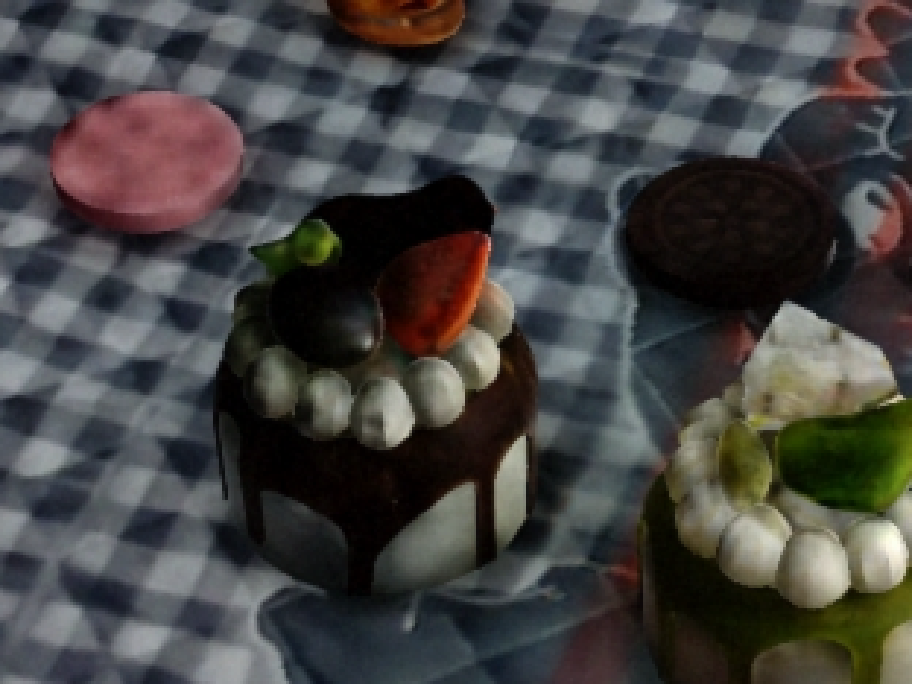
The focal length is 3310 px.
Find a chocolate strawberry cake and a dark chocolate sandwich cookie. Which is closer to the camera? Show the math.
Chocolate strawberry cake: at (393, 366), depth ≈ 66.9 cm
Dark chocolate sandwich cookie: at (717, 217), depth ≈ 76.1 cm
Compare the depths: 66.9 < 76.1
Closer: chocolate strawberry cake
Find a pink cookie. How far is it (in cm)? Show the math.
Location: (138, 165)
Opposite edges: (50, 162), (242, 162)
Size in pixels = 242 - 50 = 192 px
Physical size ≈ 4.6 cm
Depth = focal length * physical size / size in pixels = 3310 * 4.6 / 192 = 79.3 cm
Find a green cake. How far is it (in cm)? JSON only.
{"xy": [770, 638], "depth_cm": 64.1}
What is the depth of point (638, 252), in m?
0.76
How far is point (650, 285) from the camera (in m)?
0.76
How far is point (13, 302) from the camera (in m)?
0.76
